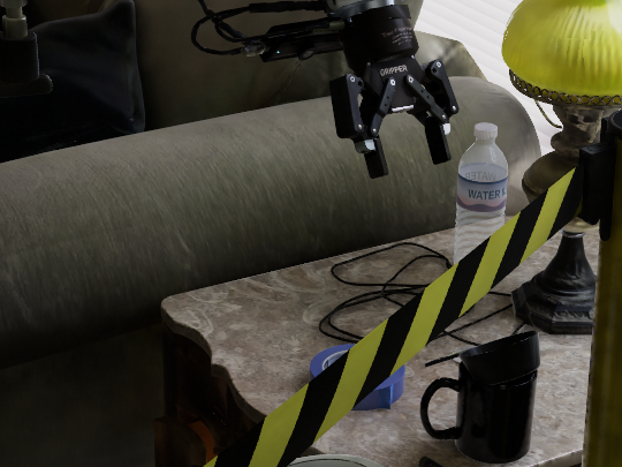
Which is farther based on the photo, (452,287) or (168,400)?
(168,400)

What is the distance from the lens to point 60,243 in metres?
2.049

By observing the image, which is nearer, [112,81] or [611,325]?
[611,325]

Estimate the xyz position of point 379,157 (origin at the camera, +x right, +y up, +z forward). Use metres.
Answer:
(0.068, 0.075, 1.675)

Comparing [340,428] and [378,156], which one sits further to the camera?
[340,428]

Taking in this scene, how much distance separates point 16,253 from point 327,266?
0.411 metres

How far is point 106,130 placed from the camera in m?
2.415

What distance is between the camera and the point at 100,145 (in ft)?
7.173

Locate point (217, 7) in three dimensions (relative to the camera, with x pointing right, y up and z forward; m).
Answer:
(-0.133, 0.320, 2.426)

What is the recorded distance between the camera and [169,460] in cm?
213.0

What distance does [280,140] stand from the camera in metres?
2.230

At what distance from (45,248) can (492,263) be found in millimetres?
880

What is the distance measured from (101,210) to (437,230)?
0.501m

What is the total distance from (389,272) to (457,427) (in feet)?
1.396

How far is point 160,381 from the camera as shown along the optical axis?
7.767 ft

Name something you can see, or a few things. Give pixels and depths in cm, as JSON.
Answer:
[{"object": "black cable", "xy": [447, 262], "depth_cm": 220.0}, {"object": "yellow table lamp", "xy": [591, 29], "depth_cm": 186.4}, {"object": "black mug", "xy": [492, 428], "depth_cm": 176.2}, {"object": "black measuring cup", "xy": [500, 362], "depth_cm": 172.6}]

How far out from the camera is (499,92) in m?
2.407

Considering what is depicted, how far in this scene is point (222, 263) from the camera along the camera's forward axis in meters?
2.161
